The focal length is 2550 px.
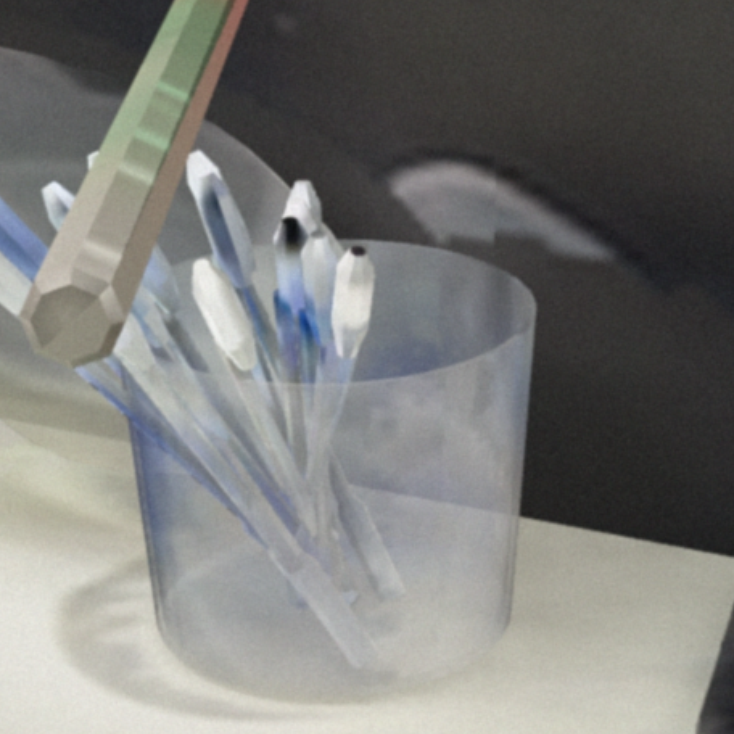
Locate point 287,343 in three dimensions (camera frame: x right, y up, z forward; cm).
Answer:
(-1.2, 0.3, 38.2)

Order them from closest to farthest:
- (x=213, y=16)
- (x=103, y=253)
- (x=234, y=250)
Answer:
(x=103, y=253)
(x=213, y=16)
(x=234, y=250)

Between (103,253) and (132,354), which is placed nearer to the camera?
(103,253)

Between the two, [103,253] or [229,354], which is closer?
[103,253]

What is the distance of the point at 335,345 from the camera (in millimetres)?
370

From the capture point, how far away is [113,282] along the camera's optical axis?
0.202ft

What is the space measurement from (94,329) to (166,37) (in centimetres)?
2.4

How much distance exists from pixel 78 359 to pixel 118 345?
296mm

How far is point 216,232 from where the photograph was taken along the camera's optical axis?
387 mm

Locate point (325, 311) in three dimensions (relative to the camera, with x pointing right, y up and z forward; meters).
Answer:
(-0.006, 0.008, 0.365)

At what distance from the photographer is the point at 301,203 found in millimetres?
374

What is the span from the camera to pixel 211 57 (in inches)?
3.27

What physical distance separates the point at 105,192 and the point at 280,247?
0.300 metres

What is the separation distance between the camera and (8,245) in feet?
1.256

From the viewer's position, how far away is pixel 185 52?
82 mm

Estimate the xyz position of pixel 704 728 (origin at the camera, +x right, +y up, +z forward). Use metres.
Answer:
(0.048, -0.051, 0.362)

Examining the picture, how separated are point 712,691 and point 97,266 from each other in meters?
0.319

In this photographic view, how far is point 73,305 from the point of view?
0.201 feet

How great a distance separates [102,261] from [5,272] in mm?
309

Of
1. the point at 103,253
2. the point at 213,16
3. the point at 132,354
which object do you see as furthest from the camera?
the point at 132,354

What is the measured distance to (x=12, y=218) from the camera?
0.383m

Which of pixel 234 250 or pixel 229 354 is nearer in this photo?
pixel 229 354
